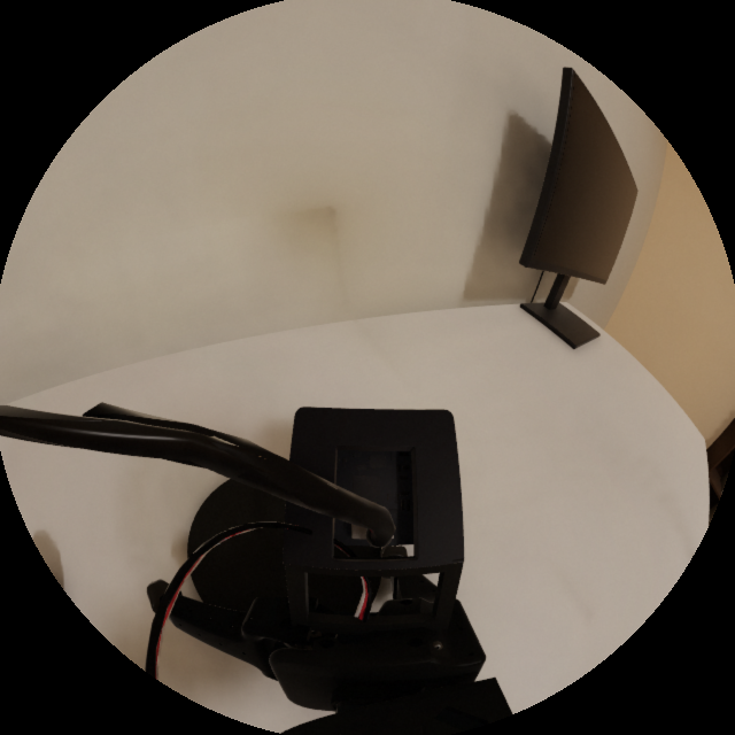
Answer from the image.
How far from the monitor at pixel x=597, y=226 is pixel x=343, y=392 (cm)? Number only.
55.1
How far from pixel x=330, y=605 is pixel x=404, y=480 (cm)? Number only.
10.5
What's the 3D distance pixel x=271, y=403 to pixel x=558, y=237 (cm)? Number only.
42.7
